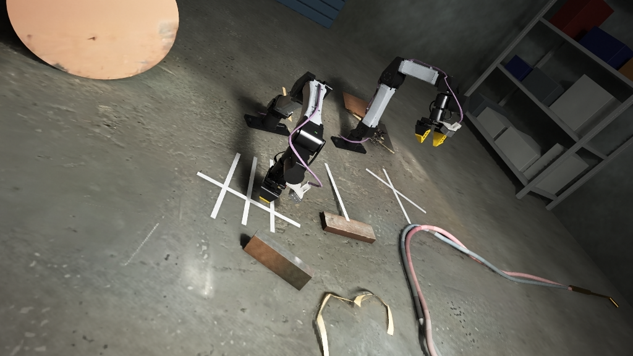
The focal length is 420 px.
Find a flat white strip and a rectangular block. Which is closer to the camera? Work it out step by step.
Flat white strip: pixel (280, 216), depth ≈ 133.5 cm
Rectangular block: pixel (269, 251), depth ≈ 112.4 cm
Compare the depths: 112.4 < 133.5
Closer: rectangular block
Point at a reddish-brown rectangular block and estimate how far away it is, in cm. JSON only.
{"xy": [338, 222], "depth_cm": 144.7}
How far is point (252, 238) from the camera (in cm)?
112.1
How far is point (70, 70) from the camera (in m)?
1.25
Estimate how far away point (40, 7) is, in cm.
109.7
